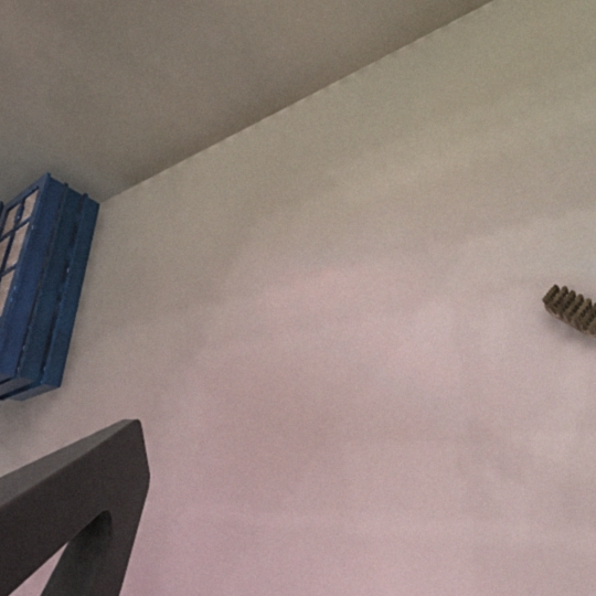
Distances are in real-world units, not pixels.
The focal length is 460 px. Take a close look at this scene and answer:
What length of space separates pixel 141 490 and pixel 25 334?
37.5 centimetres

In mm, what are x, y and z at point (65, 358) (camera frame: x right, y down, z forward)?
(-206, 53, 419)

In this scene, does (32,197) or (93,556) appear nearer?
(93,556)

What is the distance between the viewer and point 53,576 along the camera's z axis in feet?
0.21

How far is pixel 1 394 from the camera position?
423 millimetres

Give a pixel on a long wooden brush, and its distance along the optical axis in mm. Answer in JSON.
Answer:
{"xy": [579, 315], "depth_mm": 173}

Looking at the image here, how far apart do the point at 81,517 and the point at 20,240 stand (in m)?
0.46

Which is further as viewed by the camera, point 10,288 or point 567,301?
point 10,288

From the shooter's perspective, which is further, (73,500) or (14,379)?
(14,379)

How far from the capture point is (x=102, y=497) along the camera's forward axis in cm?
6.6

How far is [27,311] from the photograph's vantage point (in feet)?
1.33

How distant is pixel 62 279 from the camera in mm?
443

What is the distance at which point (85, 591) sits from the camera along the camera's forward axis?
64 mm

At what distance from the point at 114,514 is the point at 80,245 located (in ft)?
1.46

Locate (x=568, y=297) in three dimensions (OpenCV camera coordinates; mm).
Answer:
(107, 0, 177)

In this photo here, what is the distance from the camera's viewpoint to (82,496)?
0.200 feet

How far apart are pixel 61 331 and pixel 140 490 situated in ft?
1.28

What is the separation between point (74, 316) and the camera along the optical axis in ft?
1.44
